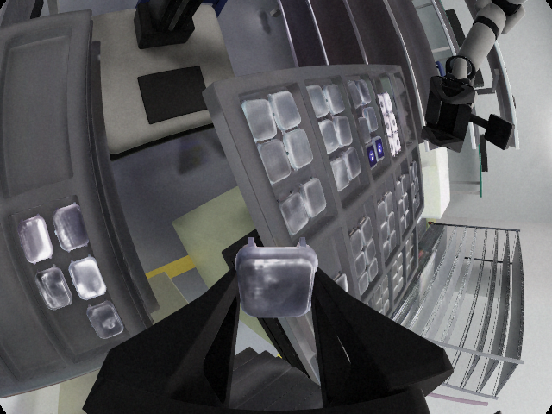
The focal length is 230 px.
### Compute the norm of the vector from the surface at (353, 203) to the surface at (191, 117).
525 mm

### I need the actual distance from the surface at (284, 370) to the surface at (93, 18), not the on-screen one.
957 mm

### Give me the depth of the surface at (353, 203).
338 mm

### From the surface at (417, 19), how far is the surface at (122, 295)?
1529 mm

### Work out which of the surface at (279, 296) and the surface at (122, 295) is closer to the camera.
the surface at (279, 296)

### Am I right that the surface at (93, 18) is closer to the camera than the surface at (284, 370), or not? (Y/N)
N

